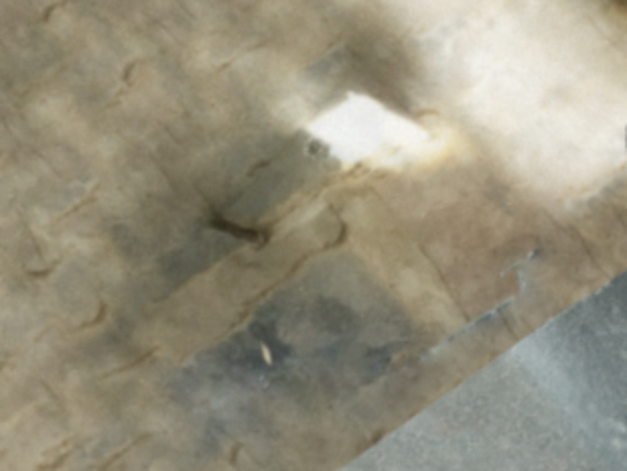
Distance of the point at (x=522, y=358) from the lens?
2.25 m

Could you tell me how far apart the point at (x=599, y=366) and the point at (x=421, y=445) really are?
0.26 m

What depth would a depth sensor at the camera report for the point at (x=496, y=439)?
2.19 m

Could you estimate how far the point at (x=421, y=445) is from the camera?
2.19 m

